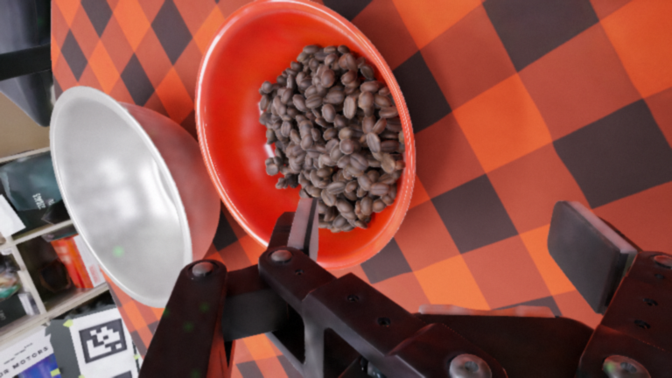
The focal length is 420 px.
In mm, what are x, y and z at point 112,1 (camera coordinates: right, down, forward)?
(-206, -173, 387)

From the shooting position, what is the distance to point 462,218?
26.1 centimetres

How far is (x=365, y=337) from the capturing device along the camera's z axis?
7.8 cm

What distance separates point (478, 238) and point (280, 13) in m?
0.175

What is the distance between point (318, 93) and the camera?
10.13 inches

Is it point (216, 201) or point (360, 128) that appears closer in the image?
point (360, 128)

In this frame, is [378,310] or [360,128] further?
[360,128]

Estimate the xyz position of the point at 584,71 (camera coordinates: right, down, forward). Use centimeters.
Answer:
(11.8, -5.6, 20.0)

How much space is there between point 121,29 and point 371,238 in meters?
0.320

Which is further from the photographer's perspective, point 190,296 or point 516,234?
point 516,234

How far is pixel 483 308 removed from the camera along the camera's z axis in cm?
27.3

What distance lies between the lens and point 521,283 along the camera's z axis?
0.253 metres

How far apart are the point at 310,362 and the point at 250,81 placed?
22.8cm

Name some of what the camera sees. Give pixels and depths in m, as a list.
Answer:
- silver bowl (137, 227): 0.438 m

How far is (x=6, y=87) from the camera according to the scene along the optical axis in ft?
4.283

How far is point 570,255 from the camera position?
140 millimetres

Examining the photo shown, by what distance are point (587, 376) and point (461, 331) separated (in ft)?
0.083

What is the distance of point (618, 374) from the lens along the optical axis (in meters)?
0.065
